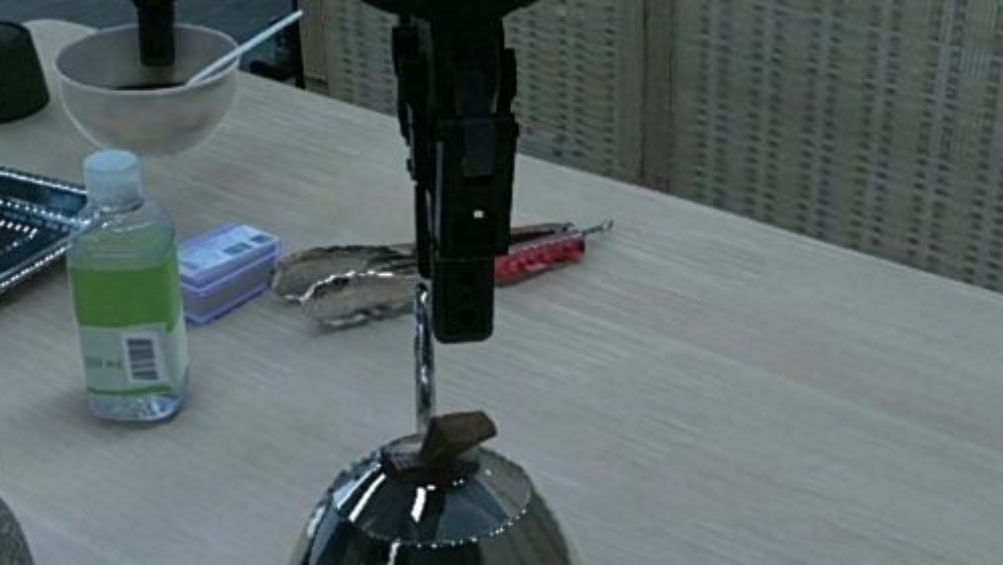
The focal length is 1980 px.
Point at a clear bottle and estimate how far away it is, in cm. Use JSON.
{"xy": [143, 362], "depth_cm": 113.5}
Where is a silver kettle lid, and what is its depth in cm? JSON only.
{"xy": [455, 481], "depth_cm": 77.2}
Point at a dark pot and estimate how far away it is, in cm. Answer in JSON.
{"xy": [3, 81], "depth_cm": 156.6}
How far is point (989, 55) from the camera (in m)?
1.74
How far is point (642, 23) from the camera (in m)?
2.01
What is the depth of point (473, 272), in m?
0.70
